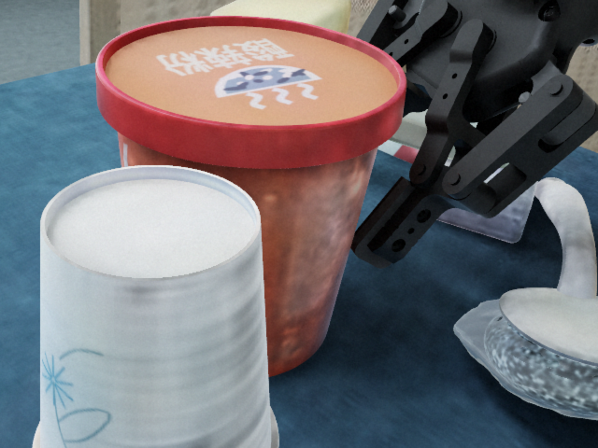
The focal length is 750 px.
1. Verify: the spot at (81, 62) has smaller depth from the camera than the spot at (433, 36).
Nope.
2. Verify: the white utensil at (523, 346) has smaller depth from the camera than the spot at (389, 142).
Yep.
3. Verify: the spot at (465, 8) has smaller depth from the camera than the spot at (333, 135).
Nope.
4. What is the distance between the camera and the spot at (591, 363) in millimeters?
273
